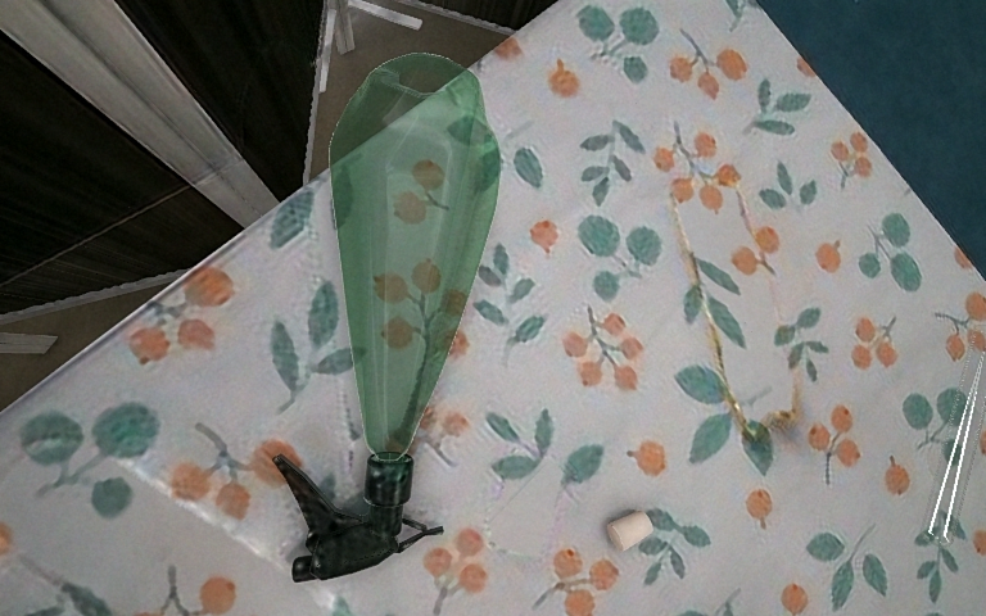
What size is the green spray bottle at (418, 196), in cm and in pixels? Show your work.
Real span ≈ 19.1 cm
Edge pixels: (404, 55), (437, 383)
Apparent span = √((437 - 404)² + (383 - 55)²) = 330 px
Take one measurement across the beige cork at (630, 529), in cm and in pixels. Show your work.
Real span ≈ 3.0 cm
Edge pixels: (611, 539), (649, 520)
Apparent span = √((649 - 611)² + (539 - 520)²) = 42 px
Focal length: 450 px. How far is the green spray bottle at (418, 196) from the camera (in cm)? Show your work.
Depth = focal length × real span / apparent span = 450 × 19.1 / 330 = 26.0 cm
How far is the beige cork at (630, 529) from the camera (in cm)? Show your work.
Depth = focal length × real span / apparent span = 450 × 3.0 / 42 = 32.1 cm
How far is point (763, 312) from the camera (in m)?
0.377
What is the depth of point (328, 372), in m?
0.307
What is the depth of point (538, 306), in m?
0.340
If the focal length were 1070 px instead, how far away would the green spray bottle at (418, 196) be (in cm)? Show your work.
Depth = focal length × real span / apparent span = 1070 × 19.1 / 330 = 61.9 cm
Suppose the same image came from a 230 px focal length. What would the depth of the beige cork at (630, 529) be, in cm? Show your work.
Depth = focal length × real span / apparent span = 230 × 3.0 / 42 = 16.4 cm
